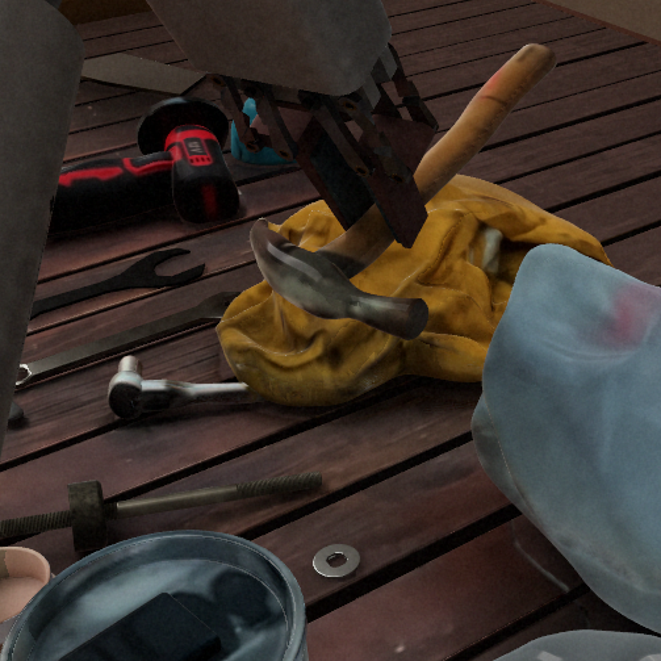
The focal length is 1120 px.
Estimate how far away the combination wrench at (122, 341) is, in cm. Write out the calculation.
Actual size ≈ 14.3 cm
Opposite edges: (25, 377), (224, 305)
Size in pixels = √((224 - 25)² + (377 - 305)²) = 212 px
Distance = focal length · actual size / size in pixels = 1120 · 14.3 / 212 = 75.5 cm
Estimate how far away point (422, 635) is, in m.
0.550
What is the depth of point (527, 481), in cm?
48.7
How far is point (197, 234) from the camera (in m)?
0.930
